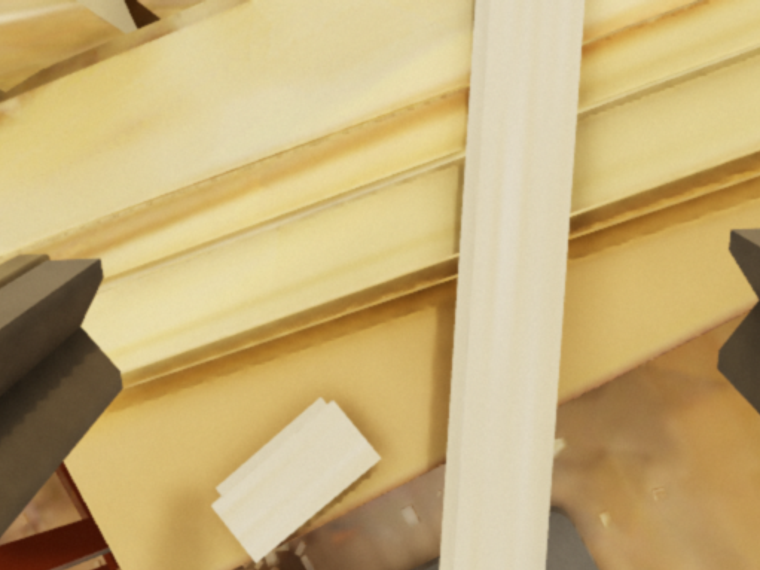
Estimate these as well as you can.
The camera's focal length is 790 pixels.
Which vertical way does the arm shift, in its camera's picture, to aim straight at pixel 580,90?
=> up
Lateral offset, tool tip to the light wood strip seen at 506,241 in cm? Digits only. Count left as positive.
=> -2.2
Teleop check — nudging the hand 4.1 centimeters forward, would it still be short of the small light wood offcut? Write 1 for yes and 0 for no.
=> 1
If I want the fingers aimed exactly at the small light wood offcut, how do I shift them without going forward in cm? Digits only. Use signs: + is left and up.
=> (+2.1, -7.4)
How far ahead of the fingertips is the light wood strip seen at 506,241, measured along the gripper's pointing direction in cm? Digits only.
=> 5.8
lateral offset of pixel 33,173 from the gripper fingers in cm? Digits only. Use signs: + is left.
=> +9.9
